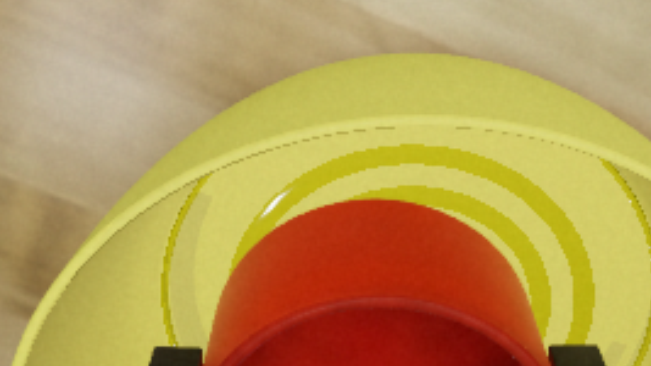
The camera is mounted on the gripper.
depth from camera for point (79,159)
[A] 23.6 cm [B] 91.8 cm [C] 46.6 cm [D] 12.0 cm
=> [A]
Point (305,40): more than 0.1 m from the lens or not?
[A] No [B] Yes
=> [B]
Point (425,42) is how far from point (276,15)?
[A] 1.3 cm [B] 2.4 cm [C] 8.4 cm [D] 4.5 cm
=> [B]
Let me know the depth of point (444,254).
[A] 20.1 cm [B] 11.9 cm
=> [A]
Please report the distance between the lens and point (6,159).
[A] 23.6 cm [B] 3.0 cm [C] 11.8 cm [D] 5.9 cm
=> [A]
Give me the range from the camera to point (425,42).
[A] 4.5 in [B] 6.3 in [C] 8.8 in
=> [C]
